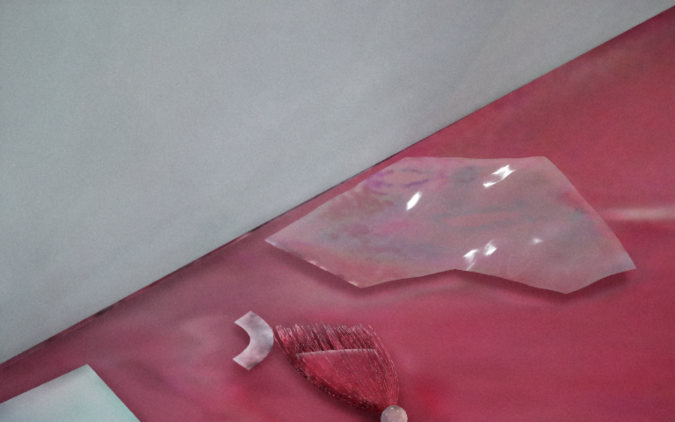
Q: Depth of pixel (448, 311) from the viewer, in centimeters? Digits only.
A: 105.7
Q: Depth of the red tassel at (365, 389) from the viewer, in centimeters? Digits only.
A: 101.9
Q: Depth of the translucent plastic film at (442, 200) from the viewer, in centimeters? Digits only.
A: 110.6
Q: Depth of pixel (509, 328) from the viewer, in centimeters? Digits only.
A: 104.9
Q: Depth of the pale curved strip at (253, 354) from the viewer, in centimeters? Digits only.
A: 103.8
